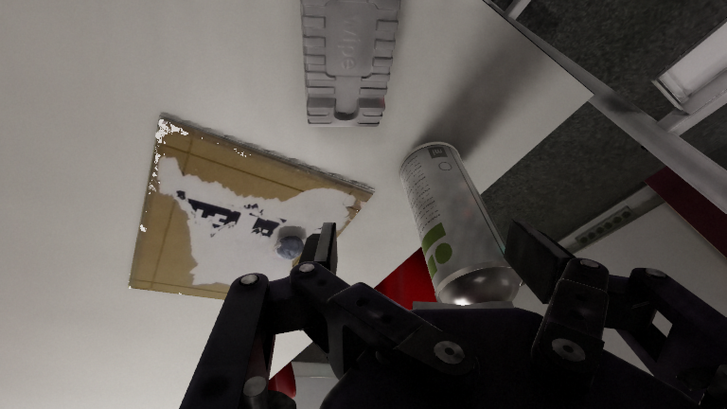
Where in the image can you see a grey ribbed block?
[340, 70]

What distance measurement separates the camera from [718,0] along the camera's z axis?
3.152ft

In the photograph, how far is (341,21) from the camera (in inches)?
6.83

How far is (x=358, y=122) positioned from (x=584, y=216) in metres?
1.948

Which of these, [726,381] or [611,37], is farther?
[611,37]

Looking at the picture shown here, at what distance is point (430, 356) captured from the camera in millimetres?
67

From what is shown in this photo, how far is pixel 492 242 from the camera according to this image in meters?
0.225

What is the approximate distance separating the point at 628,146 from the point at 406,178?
1574 mm

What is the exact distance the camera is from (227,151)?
28.1 cm

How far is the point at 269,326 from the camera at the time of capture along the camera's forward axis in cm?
10.4

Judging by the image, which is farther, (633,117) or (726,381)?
(633,117)

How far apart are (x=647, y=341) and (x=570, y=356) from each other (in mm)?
66

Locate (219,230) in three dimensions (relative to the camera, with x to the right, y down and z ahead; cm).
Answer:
(-16.6, 3.0, 35.7)

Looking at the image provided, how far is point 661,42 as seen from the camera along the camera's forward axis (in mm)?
1037

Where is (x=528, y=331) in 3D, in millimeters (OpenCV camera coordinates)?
(44, 34, 83)

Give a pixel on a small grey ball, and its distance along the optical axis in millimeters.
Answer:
(292,249), 366 millimeters

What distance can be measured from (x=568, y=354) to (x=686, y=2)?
1.453 m

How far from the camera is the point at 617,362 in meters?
0.075

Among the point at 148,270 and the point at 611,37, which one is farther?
the point at 611,37
